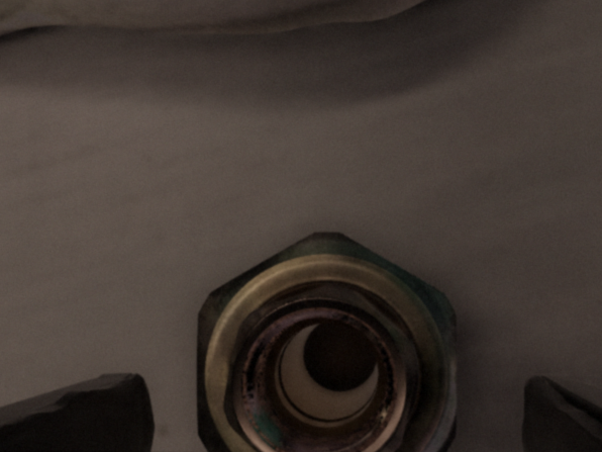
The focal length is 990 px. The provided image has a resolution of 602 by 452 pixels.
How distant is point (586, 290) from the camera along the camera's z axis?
7.23 inches

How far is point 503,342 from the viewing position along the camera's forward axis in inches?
7.27

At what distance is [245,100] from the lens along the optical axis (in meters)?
0.191

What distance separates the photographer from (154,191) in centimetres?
19.2

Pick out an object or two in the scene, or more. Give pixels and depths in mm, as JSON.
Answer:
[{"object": "metal plumbing fitting", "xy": [259, 325], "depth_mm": 137}]

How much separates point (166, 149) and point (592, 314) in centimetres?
8.7

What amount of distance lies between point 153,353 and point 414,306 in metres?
0.064

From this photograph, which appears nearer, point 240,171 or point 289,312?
point 289,312

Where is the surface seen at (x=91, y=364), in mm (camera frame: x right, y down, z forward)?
(-40, 26, 192)

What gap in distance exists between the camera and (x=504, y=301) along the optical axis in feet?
0.607

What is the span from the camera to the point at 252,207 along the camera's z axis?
0.190m

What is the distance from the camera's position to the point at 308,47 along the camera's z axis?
191mm

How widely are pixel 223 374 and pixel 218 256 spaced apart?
0.044 meters

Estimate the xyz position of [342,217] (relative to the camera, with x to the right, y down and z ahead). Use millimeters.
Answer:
(8, -2, 189)

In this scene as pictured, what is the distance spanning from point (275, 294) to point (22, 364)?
67 mm

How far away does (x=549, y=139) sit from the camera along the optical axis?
0.186 meters

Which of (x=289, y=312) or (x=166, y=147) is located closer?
(x=289, y=312)
